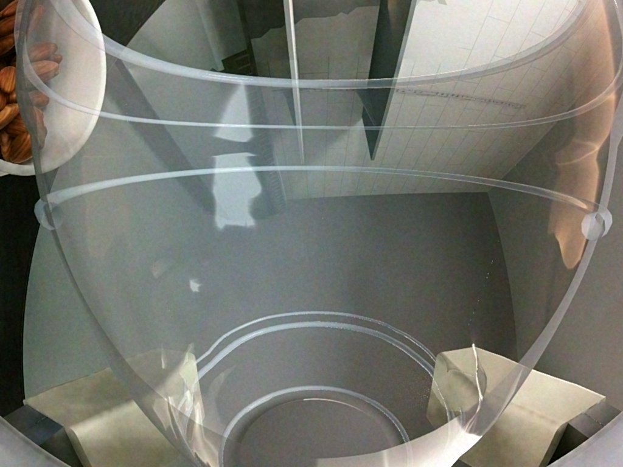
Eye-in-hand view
What depth would a depth sensor at the camera report for the clear plastic cup at [378, 162] (cm)? Reply in plain English. The depth is 8.6 cm.
Estimate the distance between the camera and the spot at [513, 53]. In cm, please. Reply in plain English. 87.4 cm or so.
Is the distance from the camera to the spot at [411, 75] greater than the distance to the spot at [238, 31]? Yes
Along the viewing direction, how far away is the spot at [191, 61] (cm)? Reply in plain English. 81.2 cm from the camera.
For my depth test, please say which of the spot at [41, 261] and the spot at [367, 9] is the farther object. Reply in plain English. That's the spot at [367, 9].
In this picture, how far from the camera is the spot at [182, 64] (cm)? Reply in plain English. About 81.6 cm.
